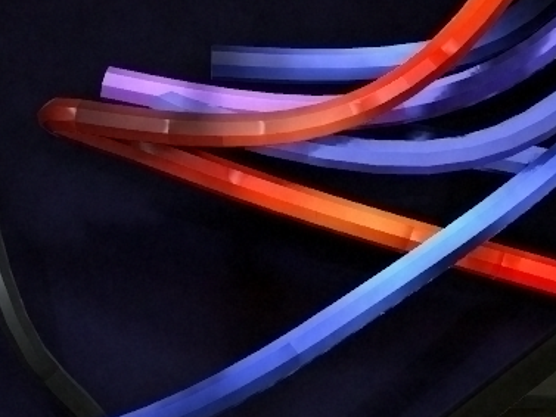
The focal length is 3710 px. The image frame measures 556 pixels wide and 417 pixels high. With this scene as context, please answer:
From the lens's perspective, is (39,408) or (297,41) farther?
(297,41)

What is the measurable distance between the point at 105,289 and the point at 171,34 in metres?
0.055

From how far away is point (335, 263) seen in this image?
60.6 cm

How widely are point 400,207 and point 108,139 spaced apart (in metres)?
0.051

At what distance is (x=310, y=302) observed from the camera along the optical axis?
0.600 metres

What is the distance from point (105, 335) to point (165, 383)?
0.044 ft

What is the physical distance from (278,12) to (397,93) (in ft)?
0.183

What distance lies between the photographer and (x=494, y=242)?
0.611m

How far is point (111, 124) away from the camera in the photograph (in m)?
0.593

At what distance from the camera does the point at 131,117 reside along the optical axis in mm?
592

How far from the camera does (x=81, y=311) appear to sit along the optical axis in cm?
59.6

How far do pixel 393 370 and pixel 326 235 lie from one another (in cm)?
2.9

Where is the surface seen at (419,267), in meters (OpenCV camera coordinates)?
(0.022, 0.009, 0.579)

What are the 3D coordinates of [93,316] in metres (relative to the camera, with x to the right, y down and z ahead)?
(-0.030, 0.017, 0.596)

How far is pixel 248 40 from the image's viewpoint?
2.079 feet

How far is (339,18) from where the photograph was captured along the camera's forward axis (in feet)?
2.093

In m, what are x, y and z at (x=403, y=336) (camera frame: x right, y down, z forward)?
(0.020, 0.021, 0.598)

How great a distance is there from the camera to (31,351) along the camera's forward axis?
1.873 feet

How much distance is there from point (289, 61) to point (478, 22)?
37mm
